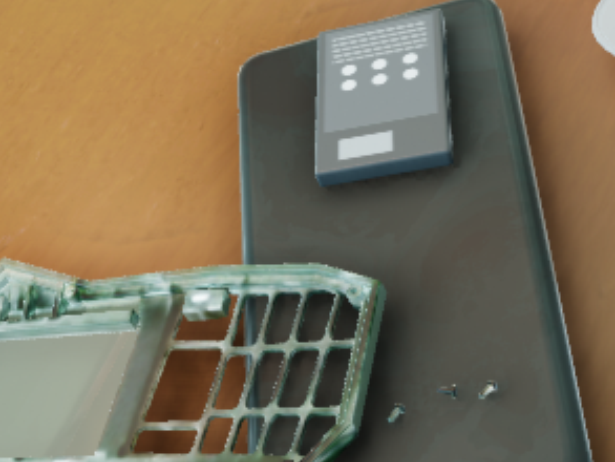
What's the as-the-crow-flies distance from the dark grey electronic module near (x=408, y=110) to the point at (x=586, y=341)? Answer: Approx. 7.7 centimetres.
what is distance of the dark grey electronic module near (x=408, y=110) to the camera Answer: Approx. 39.2 centimetres.
Is the distance from the camera to the point at (x=366, y=418) greater than the distance to the point at (x=99, y=152)? Answer yes or no. Answer: No.
How far is the point at (x=366, y=418) from the point at (x=129, y=431)? Answer: Approx. 5.8 centimetres.
Depth-wise, which is further back, the point at (x=13, y=5) or the point at (x=129, y=431)? Answer: The point at (x=13, y=5).
